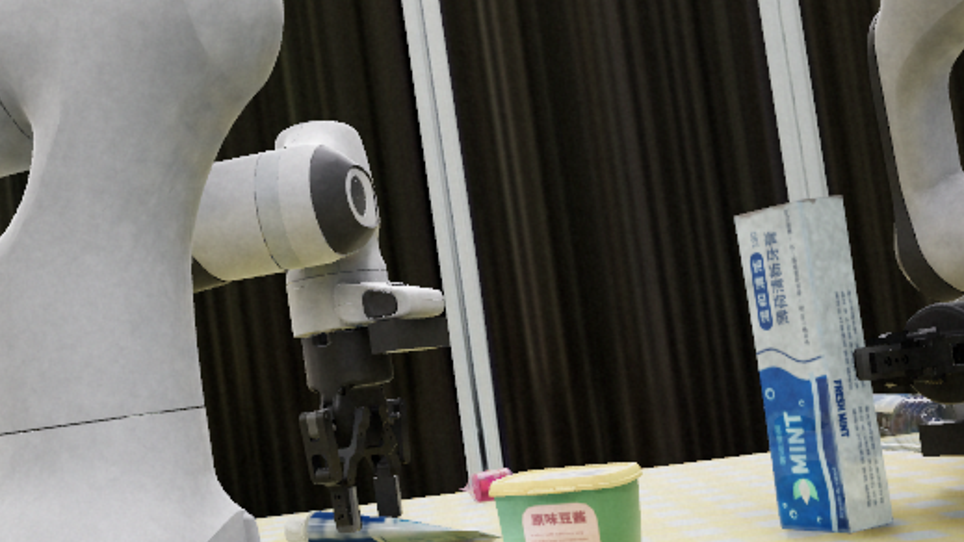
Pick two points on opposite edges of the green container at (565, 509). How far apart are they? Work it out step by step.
Physical size ≈ 8.8 cm
Edge pixels: (501, 529), (640, 518)
Apparent size = sqrt((640 - 501)^2 + (529 - 518)^2) = 139 px
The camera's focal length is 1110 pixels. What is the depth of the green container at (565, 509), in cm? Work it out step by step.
Depth = focal length * physical size / apparent size = 1110 * 8.8 / 139 = 70.3 cm
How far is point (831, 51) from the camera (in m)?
1.78
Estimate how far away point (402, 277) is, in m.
1.81
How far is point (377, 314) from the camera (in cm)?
90.4
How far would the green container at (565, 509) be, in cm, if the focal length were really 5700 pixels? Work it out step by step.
Depth = focal length * physical size / apparent size = 5700 * 8.8 / 139 = 360.9 cm
